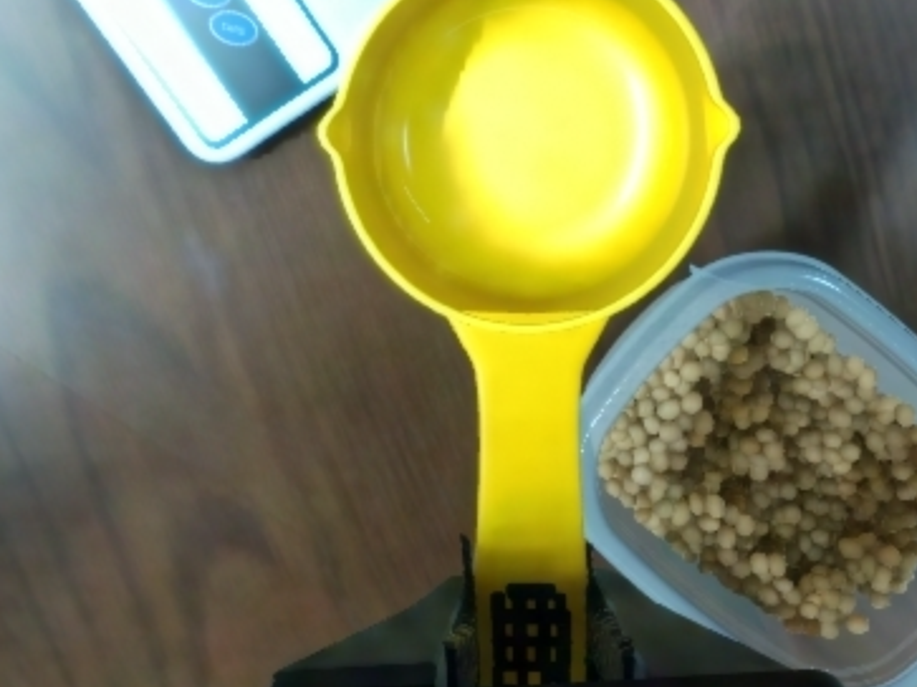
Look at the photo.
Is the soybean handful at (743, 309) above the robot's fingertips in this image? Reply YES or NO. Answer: YES.
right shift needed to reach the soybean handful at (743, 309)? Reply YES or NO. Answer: YES.
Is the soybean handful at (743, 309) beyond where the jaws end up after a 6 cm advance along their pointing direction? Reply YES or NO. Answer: YES.
